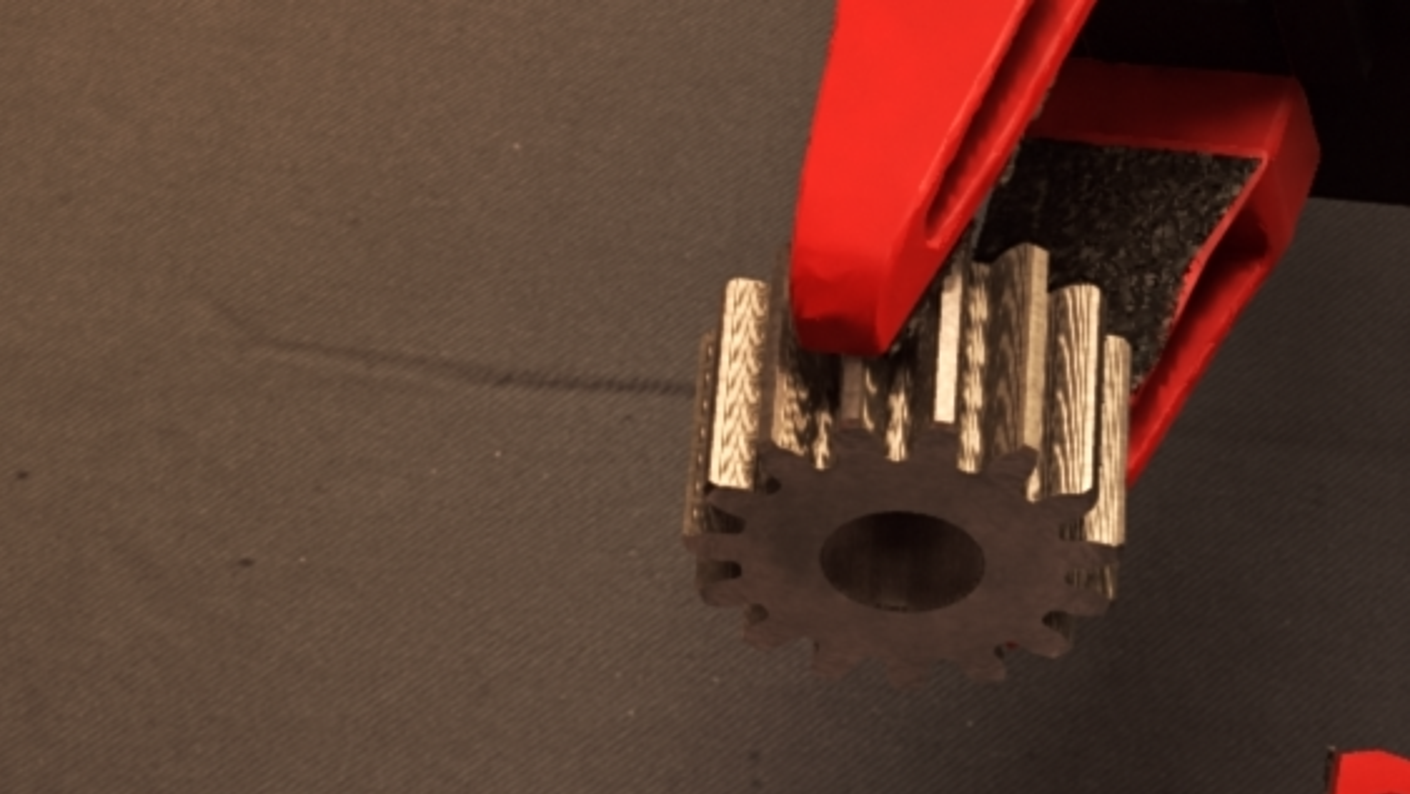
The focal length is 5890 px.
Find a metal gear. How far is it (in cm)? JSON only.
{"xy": [988, 429], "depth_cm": 55.0}
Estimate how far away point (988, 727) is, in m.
0.798
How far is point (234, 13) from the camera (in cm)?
92.7
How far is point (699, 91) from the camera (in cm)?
90.5
